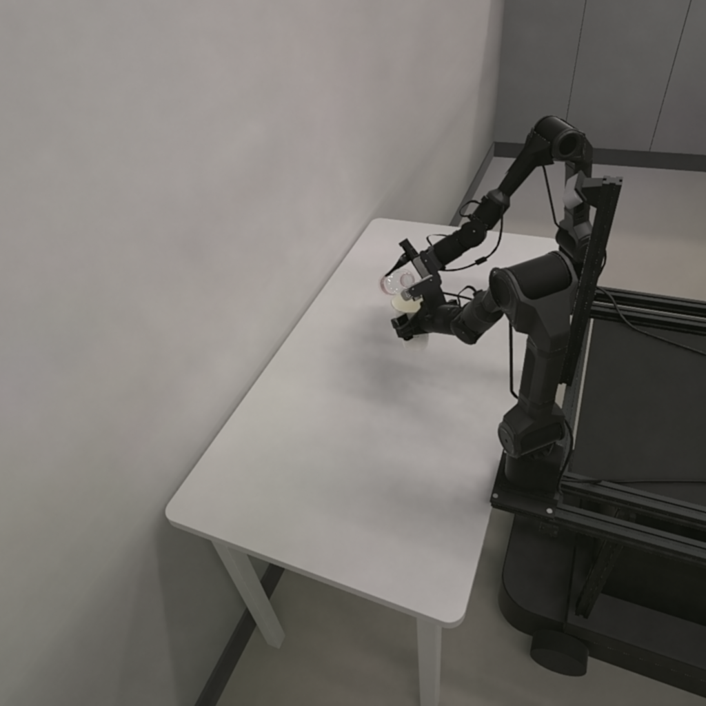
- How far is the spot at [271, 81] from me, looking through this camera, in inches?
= 46.3
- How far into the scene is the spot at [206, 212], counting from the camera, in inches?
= 41.8
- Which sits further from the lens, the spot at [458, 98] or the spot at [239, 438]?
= spot at [458, 98]
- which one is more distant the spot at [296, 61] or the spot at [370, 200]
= spot at [370, 200]
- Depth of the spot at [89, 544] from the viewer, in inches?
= 37.2
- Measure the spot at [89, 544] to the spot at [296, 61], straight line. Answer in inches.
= 43.0
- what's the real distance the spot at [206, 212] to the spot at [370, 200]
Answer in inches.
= 35.1
